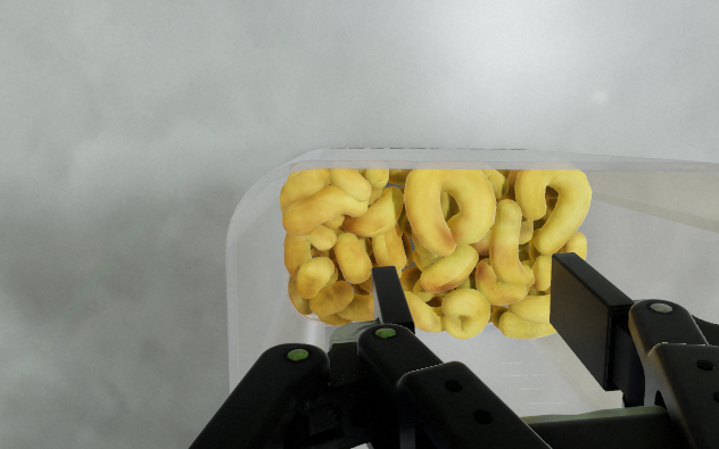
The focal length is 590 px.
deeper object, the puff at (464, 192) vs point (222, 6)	point (222, 6)
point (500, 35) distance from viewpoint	30 cm
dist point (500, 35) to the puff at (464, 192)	10 cm
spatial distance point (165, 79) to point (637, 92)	24 cm
